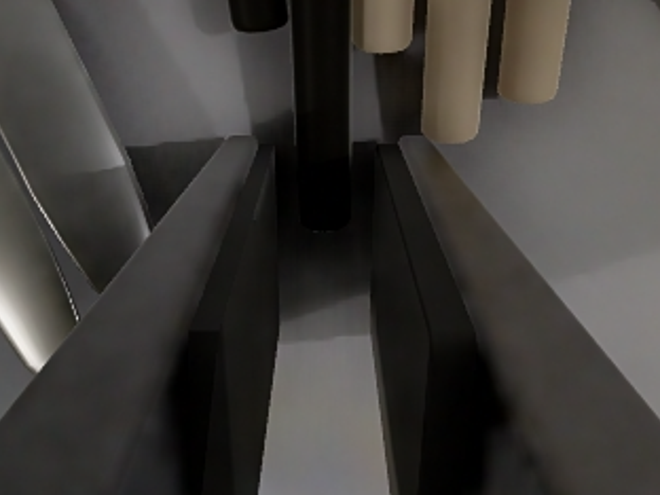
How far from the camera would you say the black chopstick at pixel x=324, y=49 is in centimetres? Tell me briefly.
The depth is 7.5 centimetres.
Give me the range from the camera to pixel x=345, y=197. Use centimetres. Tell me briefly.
About 8.6 centimetres from the camera.
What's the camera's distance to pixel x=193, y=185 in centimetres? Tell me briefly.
About 6.8 centimetres.
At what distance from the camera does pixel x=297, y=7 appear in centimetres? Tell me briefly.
7.4 centimetres or so.
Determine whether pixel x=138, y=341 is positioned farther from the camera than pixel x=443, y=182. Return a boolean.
False
